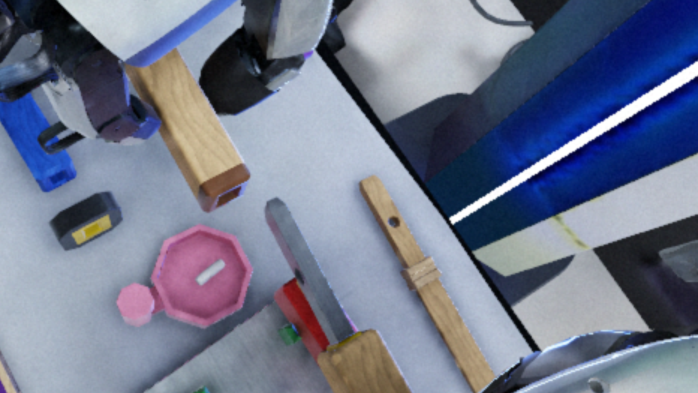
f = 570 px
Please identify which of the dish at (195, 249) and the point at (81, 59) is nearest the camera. the point at (81, 59)
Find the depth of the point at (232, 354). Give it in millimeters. 318 millimetres
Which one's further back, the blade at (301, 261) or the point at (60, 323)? the point at (60, 323)
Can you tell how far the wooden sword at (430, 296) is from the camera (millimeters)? 383 millimetres
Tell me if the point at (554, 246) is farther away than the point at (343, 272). yes
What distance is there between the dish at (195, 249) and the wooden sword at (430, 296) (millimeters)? 153 millimetres
